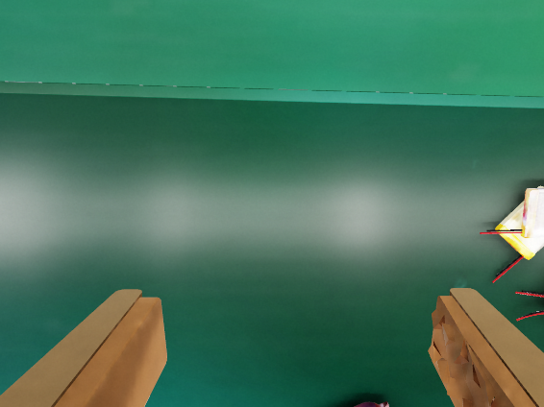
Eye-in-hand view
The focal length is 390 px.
**Question:** Could you estimate how far the point at [494, 191] is from the camera? I need it in inches.
**Answer:** 6.6 inches.

**Question:** Would you say the point at [214, 237] sits under 4 inches away from the camera?
**Answer:** No.

**Question:** Can you tell how far the point at [407, 61] is from the camera? I need it in inches.
**Answer:** 6.2 inches.

**Question:** the depth at the point at [467, 237]? I need it in inches.
**Answer:** 6.8 inches.

